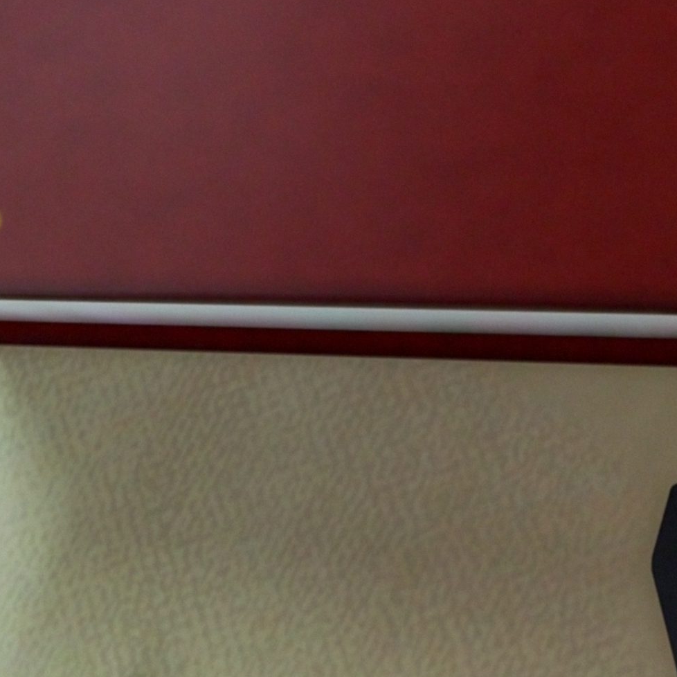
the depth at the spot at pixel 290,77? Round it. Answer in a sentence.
In this image, the depth of the spot at pixel 290,77 is roughly 9 cm.

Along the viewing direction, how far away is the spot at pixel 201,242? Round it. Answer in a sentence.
The distance between the lens and the spot at pixel 201,242 is 9 cm.

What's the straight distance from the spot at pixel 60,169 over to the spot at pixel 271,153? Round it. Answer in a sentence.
The direct distance between the spot at pixel 60,169 and the spot at pixel 271,153 works out to 2 cm.

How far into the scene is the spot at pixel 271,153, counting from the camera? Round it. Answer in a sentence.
The spot at pixel 271,153 lies at roughly 9 cm from the camera.

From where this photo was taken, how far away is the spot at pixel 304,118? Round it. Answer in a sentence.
The spot at pixel 304,118 is at a depth of 9 cm.

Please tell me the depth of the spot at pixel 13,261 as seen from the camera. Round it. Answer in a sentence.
The spot at pixel 13,261 sits 9 cm from the camera.

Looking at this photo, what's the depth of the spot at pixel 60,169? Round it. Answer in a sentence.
In this image, the depth of the spot at pixel 60,169 is roughly 9 cm.

